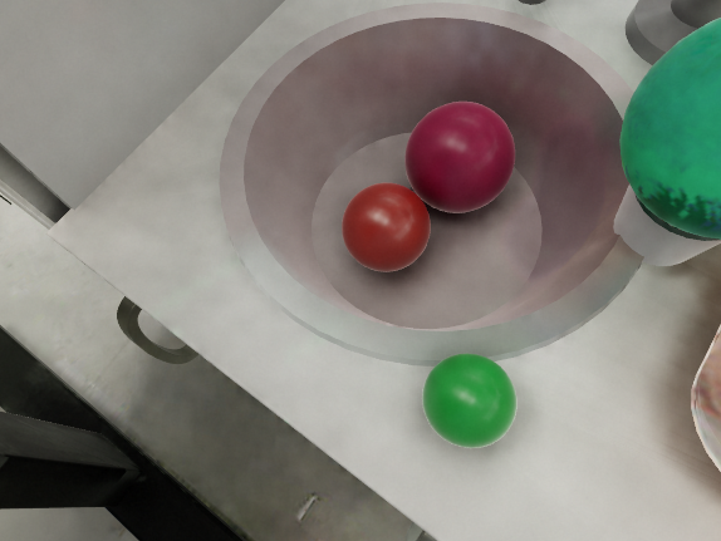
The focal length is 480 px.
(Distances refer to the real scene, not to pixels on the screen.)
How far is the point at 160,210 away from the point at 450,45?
0.15 metres

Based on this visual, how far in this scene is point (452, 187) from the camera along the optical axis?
20.9 centimetres

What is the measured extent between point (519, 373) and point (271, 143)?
141mm

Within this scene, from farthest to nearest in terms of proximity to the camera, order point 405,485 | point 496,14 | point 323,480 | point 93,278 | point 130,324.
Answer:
point 93,278 > point 323,480 > point 130,324 > point 496,14 > point 405,485

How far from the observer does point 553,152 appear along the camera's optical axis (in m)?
0.23

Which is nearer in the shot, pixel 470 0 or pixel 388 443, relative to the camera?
pixel 388 443

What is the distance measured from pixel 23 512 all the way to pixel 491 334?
0.71 metres

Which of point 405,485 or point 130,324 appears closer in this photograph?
point 405,485

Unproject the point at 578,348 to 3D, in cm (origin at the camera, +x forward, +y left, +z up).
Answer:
(16.0, -7.1, -2.6)

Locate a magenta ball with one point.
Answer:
(444, 170)

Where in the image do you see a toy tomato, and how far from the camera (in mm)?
[390, 230], 200 mm

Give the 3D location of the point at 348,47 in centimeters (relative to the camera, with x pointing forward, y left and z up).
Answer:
(22.8, 0.6, 10.4)

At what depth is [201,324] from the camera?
0.564 ft

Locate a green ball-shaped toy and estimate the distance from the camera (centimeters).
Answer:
[471,391], 13.4 centimeters

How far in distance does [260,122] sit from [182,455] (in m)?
0.55

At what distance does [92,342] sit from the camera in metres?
0.70

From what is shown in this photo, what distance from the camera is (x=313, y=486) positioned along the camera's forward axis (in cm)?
59.5

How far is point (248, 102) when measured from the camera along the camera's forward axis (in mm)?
211

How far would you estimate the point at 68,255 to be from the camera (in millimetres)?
765

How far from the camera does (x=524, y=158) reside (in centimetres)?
24.5
